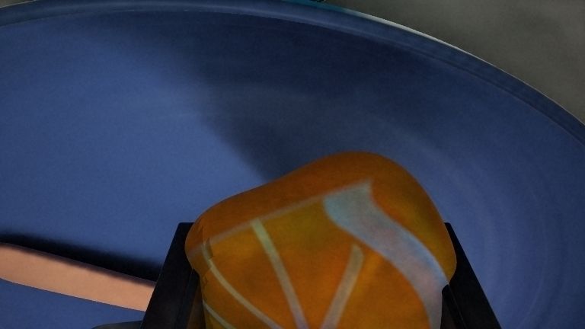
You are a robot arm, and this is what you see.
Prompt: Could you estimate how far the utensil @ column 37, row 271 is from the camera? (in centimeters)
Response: about 16.9 cm

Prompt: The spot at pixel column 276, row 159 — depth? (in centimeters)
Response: about 14.4 cm

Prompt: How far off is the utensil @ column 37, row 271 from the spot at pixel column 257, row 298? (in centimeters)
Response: about 11.1 cm

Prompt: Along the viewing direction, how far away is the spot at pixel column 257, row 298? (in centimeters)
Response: about 9.0 cm

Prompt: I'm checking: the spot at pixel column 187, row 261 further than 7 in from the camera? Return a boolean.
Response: false

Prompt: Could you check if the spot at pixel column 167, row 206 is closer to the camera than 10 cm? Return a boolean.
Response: false

